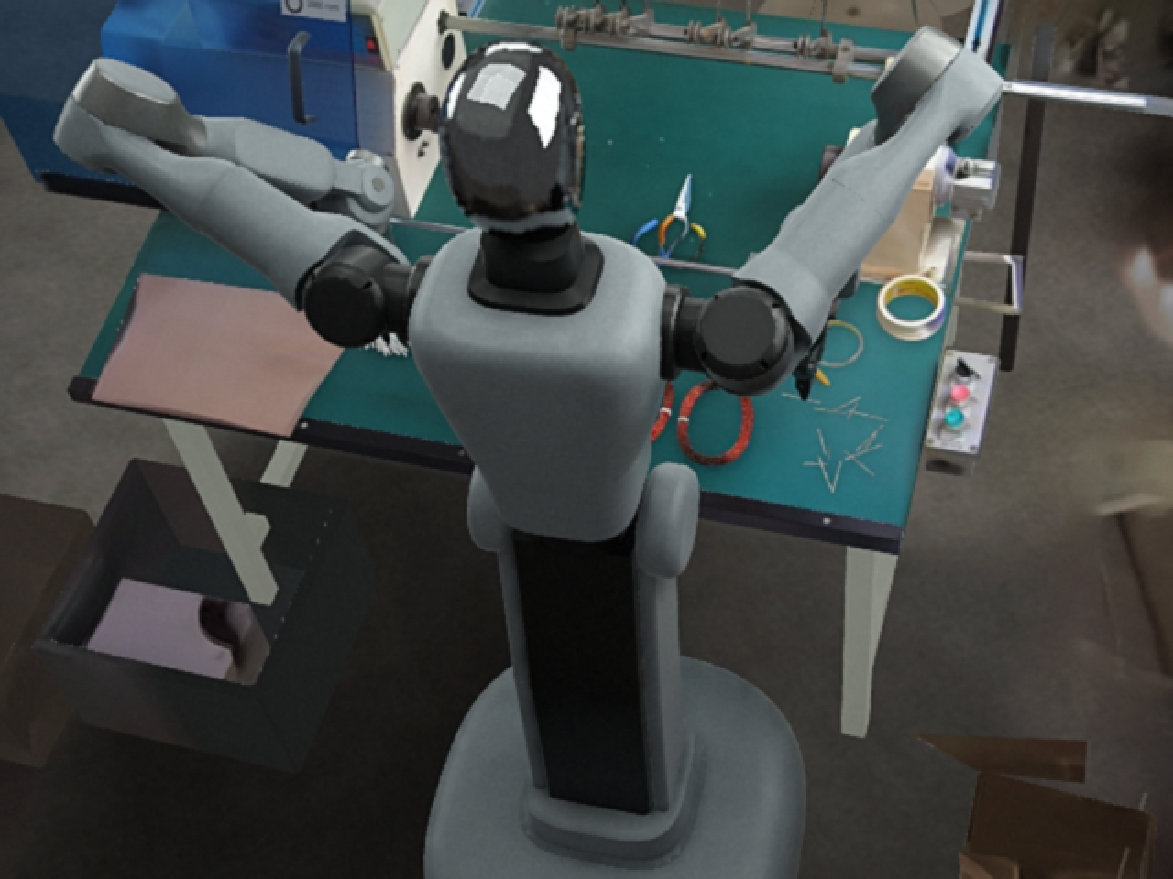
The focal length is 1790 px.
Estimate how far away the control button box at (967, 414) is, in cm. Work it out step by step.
Actual size ≈ 7.6 cm
Edges: (933, 408), (988, 419)
Size in pixels = √((988 - 933)² + (419 - 408)²) = 56 px
Depth = focal length · actual size / size in pixels = 1790 · 7.6 / 56 = 242.9 cm
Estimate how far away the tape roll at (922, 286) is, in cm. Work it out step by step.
Actual size ≈ 9.5 cm
Edges: (878, 307), (945, 307)
Size in pixels = 945 - 878 = 67 px
Depth = focal length · actual size / size in pixels = 1790 · 9.5 / 67 = 253.8 cm
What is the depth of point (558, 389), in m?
1.839
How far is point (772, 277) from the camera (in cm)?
186.7
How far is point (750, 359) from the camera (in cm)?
184.5
